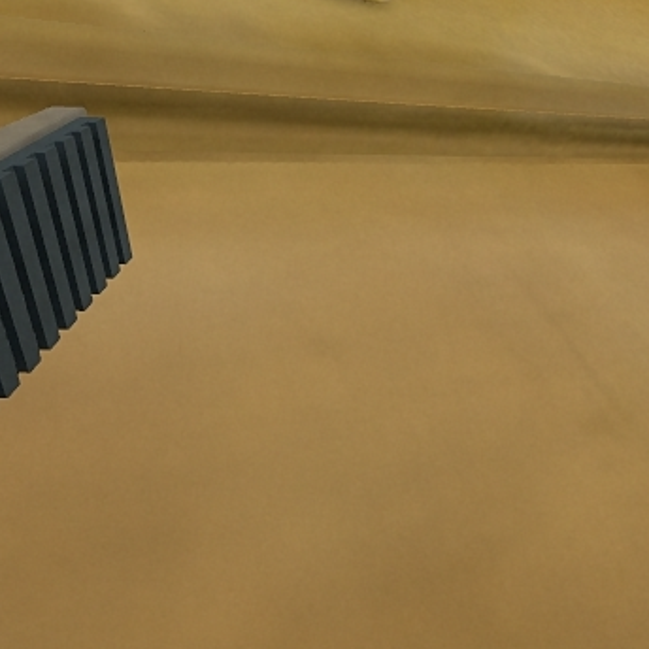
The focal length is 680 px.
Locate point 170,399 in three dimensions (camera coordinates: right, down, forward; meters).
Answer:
(-0.045, 0.022, 0.216)

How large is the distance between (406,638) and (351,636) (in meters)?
0.015

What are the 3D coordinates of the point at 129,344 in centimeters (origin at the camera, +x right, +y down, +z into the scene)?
(-6.0, 0.6, 22.5)

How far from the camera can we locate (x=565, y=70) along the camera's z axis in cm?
33.7

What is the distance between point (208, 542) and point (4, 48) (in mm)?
161

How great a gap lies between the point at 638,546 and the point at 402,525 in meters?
0.087

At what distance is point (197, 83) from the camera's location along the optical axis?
10.05 inches

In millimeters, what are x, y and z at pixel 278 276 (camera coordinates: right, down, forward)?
(-16, -18, 262)

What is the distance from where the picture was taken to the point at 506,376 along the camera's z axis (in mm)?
262

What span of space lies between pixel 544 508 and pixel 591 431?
0.046 meters

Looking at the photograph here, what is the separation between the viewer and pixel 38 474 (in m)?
0.191

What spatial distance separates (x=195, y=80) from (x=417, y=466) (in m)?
0.159

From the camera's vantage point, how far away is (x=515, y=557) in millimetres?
211

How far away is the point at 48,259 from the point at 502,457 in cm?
19.1

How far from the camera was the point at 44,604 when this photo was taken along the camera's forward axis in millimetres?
172

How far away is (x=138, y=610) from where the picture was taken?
0.176 meters

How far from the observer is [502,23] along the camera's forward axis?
352 millimetres

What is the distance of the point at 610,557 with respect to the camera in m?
0.221
